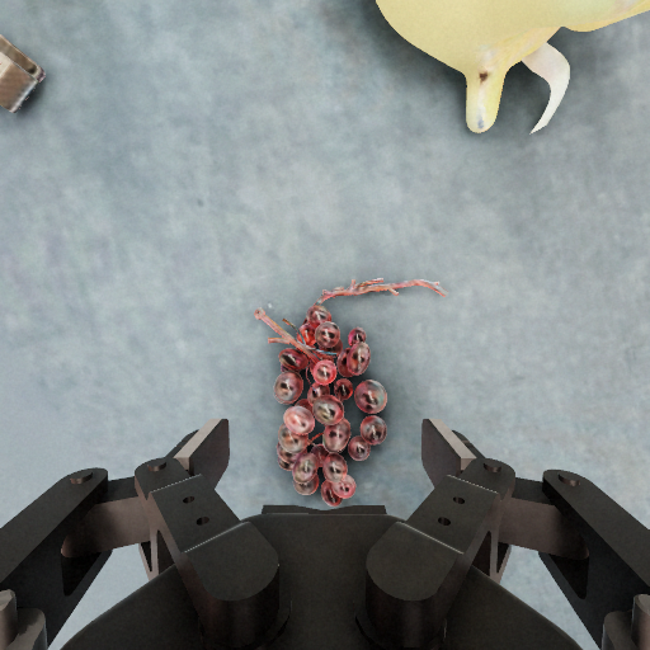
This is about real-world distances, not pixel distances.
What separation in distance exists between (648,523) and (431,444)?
0.766 feet

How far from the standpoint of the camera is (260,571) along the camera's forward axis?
0.168 ft

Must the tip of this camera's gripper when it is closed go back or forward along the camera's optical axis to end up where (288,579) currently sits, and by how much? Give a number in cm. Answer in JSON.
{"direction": "back", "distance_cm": 8.8}

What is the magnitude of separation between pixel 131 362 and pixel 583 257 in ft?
1.052

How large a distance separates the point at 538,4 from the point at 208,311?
228 millimetres

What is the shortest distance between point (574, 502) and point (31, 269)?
0.315 meters

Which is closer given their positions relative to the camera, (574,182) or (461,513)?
(461,513)

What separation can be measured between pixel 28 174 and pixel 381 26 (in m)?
0.257

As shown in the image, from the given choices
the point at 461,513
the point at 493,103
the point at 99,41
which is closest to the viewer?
the point at 461,513

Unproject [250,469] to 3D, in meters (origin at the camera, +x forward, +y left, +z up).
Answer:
(0.232, 0.054, -0.104)

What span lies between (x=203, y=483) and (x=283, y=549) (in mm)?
26

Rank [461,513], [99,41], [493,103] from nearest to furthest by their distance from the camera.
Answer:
1. [461,513]
2. [493,103]
3. [99,41]

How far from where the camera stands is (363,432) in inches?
8.47

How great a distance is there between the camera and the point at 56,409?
23.1 cm

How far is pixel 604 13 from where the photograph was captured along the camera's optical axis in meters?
0.125

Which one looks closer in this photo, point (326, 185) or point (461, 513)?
point (461, 513)

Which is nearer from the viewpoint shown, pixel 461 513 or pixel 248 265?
pixel 461 513

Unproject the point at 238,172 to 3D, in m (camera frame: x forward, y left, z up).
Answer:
(0.217, 0.059, 0.103)

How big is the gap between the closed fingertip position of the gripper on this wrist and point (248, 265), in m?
0.128

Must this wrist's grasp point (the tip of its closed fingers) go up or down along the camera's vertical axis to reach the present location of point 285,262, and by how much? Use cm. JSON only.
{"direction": "up", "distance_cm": 9.3}

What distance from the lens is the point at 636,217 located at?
0.702 feet

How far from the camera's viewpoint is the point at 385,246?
0.219 metres

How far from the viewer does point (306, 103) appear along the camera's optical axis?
8.37 inches

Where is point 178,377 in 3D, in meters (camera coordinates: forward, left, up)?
(0.228, 0.104, -0.037)

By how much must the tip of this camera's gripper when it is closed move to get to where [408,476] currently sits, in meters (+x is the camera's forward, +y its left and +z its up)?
(0.082, -0.060, -0.059)

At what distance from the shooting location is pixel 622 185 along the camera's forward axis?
8.38 inches

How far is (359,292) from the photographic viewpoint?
0.216m
